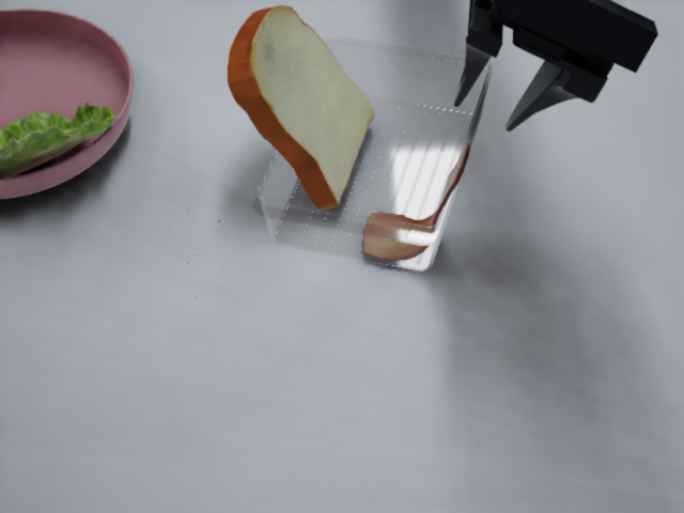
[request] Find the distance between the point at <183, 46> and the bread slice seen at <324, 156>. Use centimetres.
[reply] 22.6
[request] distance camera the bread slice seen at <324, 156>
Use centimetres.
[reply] 106.4
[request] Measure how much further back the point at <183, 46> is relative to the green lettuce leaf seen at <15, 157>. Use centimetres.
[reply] 16.0
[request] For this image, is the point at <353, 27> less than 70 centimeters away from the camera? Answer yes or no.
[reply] no
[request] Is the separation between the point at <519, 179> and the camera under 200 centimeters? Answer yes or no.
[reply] yes
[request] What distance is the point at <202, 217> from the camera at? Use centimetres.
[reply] 108.6
